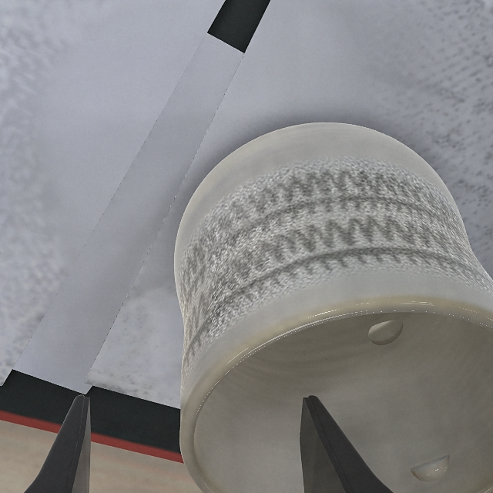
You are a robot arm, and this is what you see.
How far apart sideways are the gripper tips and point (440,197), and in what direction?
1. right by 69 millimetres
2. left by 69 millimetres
1.

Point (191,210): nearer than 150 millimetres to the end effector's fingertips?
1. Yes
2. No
1.

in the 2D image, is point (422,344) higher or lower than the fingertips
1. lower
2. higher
2.

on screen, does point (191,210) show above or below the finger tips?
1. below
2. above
2.

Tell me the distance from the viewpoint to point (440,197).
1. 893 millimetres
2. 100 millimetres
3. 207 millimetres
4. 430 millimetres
3.

